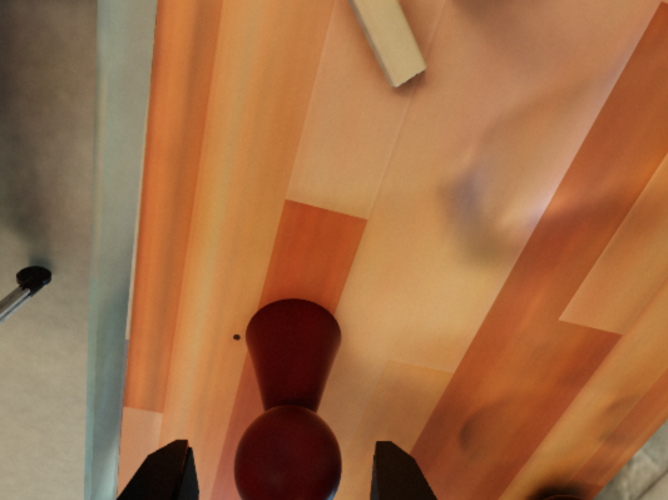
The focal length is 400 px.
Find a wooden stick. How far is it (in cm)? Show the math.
Location: (384, 24)
Endpoints: (369, 44), (409, 25)
Size in pixels = √((409 - 369)² + (44 - 25)²) = 44 px
Real size ≈ 1.2 cm
Depth = focal length × real size / size in pixels = 400 × 1.2 / 44 = 10.9 cm
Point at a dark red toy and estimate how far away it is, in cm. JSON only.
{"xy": [267, 460], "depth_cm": 10.1}
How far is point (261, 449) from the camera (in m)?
0.103
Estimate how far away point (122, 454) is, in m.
0.195
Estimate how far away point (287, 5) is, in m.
0.113
